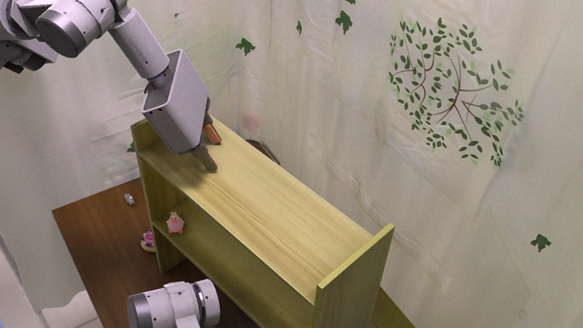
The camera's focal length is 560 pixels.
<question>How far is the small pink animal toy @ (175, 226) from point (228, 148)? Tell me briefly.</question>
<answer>The estimated distance from point (228, 148) to the small pink animal toy @ (175, 226) is 0.187 m.</answer>
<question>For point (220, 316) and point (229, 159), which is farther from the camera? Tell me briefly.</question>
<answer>When point (220, 316) and point (229, 159) are compared by camera distance, the farther is point (220, 316).</answer>
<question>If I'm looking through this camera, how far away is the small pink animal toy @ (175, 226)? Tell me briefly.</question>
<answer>Measured from the camera, the small pink animal toy @ (175, 226) is 0.999 m away.</answer>
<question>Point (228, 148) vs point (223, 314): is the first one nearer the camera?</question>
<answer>Yes</answer>
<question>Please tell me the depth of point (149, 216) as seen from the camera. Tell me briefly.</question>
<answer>Point (149, 216) is at a depth of 1.030 m.</answer>
